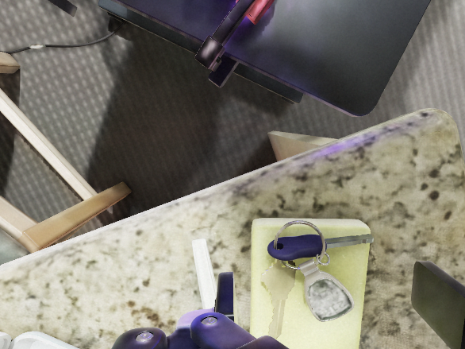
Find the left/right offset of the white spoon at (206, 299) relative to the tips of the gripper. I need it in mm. left by 58
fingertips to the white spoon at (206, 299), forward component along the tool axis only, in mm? 58
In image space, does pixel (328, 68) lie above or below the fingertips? Above
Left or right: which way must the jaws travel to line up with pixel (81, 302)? left
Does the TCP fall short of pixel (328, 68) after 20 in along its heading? No
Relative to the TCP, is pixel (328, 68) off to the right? Yes
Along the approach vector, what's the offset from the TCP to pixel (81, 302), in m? 0.062
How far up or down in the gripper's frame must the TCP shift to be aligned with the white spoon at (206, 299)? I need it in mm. down by 40
